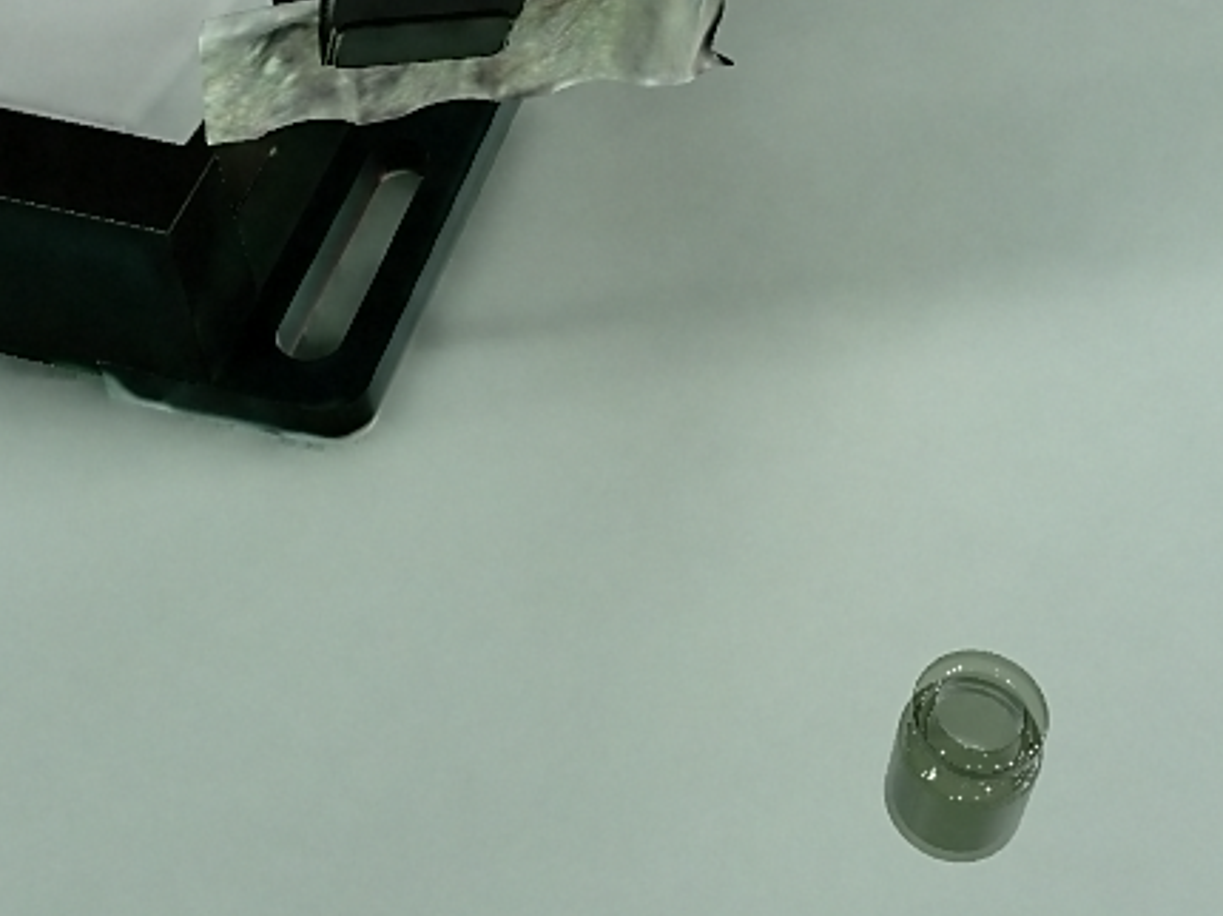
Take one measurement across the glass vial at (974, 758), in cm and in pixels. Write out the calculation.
Actual span ≈ 2.1 cm
Edges: (896, 739), (1037, 774)
Apparent span = √((1037 - 896)² + (774 - 739)²) = 145 px
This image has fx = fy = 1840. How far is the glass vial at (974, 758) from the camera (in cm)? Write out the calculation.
Depth = focal length · actual span / apparent span = 1840 · 2.1 / 145 = 26.6 cm
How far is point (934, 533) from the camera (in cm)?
32.1
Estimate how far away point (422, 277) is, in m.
0.349
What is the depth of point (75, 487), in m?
0.325
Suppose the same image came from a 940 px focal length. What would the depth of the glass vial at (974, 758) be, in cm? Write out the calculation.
Depth = focal length · actual span / apparent span = 940 · 2.1 / 145 = 13.6 cm
